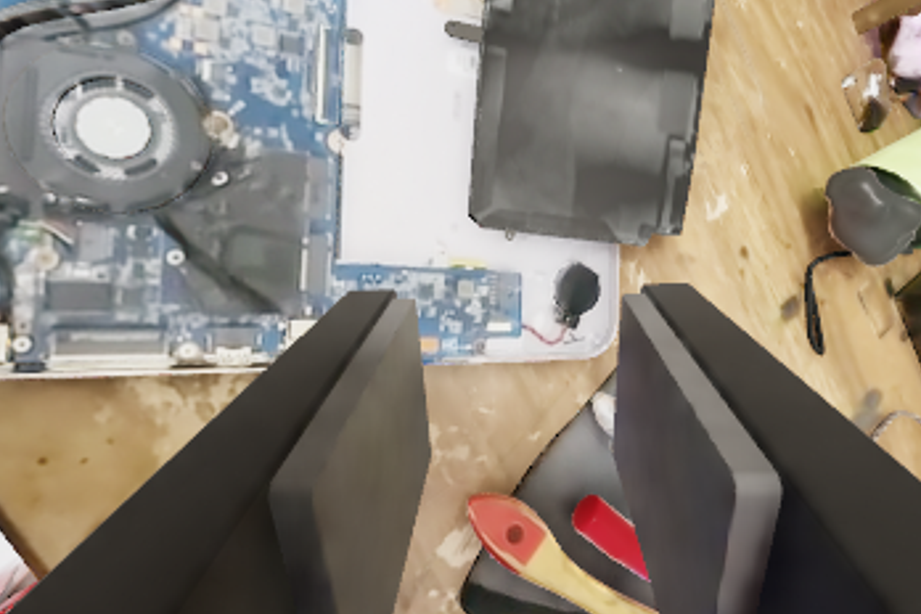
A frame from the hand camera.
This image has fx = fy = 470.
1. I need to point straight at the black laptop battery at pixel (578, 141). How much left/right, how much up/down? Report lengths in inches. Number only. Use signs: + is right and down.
(1.0, -1.0)
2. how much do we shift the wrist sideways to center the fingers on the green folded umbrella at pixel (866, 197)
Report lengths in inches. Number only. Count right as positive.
6.7
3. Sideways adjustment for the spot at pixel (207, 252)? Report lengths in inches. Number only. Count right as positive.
-4.1
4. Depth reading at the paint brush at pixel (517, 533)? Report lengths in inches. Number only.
7.7
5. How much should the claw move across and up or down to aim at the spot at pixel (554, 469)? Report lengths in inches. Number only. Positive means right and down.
(0.7, 4.4)
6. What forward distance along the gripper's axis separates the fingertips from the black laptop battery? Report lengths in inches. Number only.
6.0
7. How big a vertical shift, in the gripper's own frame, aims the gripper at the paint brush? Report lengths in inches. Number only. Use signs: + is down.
4.9
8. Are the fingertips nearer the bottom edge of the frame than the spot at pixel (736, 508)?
no
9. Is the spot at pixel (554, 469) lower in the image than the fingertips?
yes
